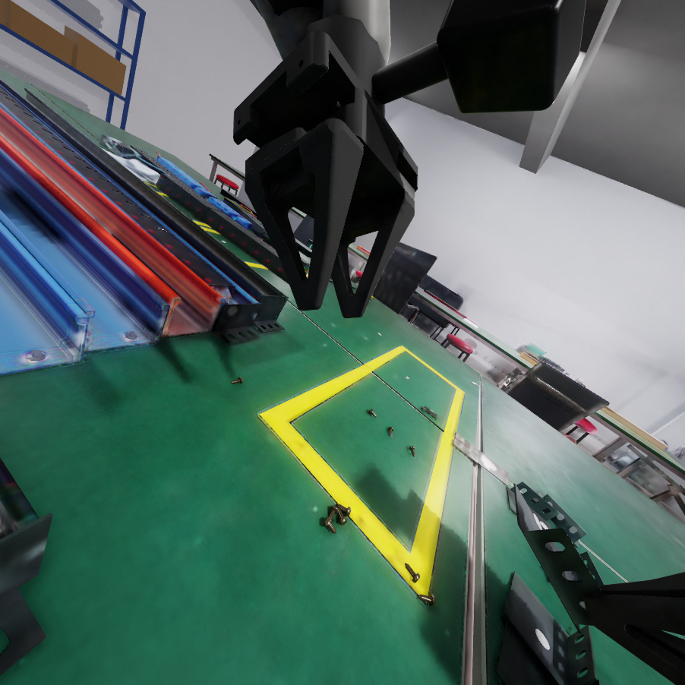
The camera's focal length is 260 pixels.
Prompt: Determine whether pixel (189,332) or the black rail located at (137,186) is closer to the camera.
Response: pixel (189,332)

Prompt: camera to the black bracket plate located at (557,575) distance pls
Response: Maybe 160 mm.

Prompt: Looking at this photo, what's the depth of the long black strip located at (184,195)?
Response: That's 703 mm.

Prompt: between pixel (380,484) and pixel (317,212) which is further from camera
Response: I'd go with pixel (380,484).

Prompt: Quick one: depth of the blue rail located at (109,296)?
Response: The camera is 267 mm from the blue rail located at (109,296).

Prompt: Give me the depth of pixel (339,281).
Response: It's 178 mm away.

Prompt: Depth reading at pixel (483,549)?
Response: Around 254 mm.

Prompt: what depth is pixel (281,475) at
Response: Roughly 207 mm from the viewpoint.

